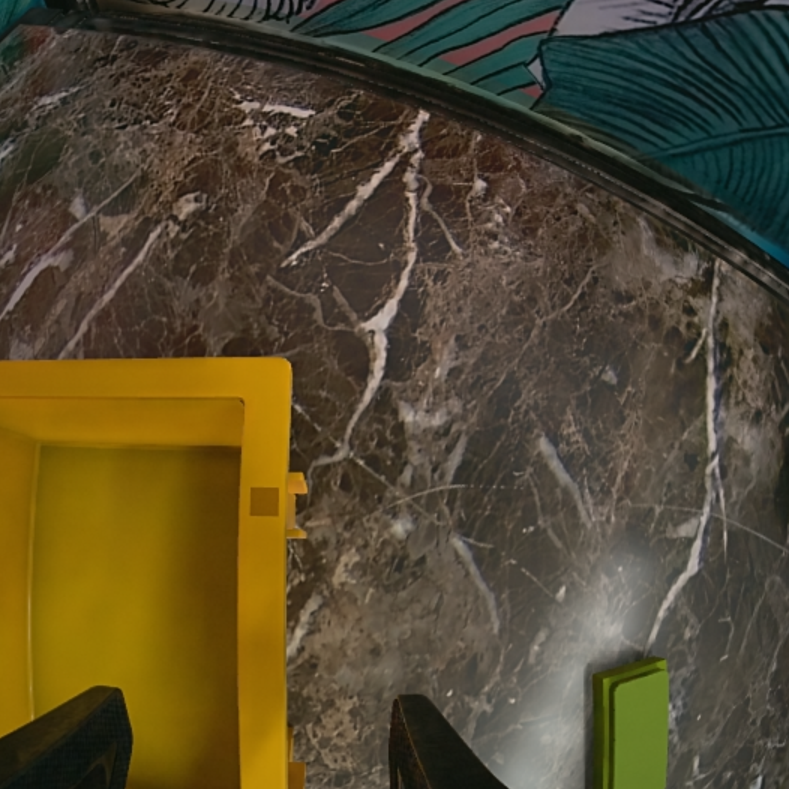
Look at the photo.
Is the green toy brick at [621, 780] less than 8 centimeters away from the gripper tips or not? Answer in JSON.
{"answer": false}
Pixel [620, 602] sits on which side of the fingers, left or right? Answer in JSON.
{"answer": "right"}
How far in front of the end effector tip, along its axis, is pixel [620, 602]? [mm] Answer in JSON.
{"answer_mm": 97}
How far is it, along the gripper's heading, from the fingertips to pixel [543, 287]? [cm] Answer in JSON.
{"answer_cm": 15.8}
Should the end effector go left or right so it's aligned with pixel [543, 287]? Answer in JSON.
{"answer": "right"}
